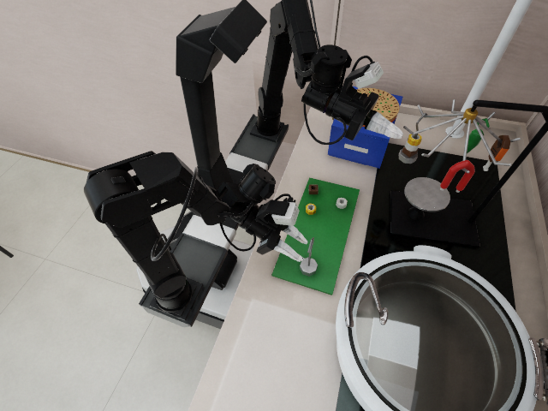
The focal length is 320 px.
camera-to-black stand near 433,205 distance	77.6 centimetres
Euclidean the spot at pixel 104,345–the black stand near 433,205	164.5 centimetres
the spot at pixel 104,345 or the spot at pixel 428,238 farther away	the spot at pixel 104,345
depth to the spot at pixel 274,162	163.8 centimetres
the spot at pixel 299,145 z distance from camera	106.1 centimetres
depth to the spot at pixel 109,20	129.5 centimetres
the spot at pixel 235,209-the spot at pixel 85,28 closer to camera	the spot at pixel 235,209
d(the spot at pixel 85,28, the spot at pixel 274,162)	99.1 centimetres
